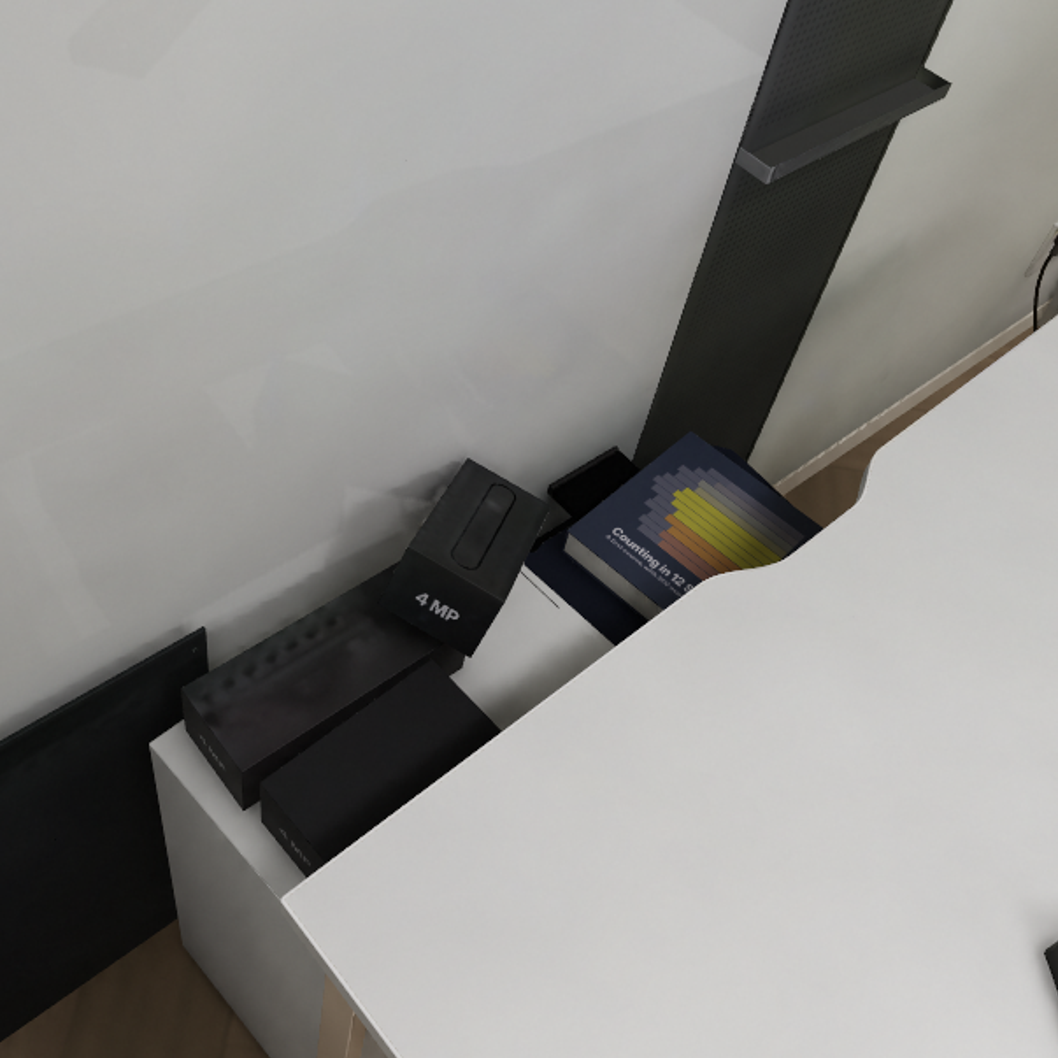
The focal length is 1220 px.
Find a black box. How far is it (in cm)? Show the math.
Position in the image: (471, 564)
Endpoints: (419, 528), (513, 583)
Size in pixels = √((513 - 419)² + (583 - 528)²) = 109 px
Actual size ≈ 10.1 cm
Depth = focal length × actual size / size in pixels = 1220 × 10.1 / 109 = 113.0 cm
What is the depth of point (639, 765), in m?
0.97
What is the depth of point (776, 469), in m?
2.05
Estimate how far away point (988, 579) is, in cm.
113.2
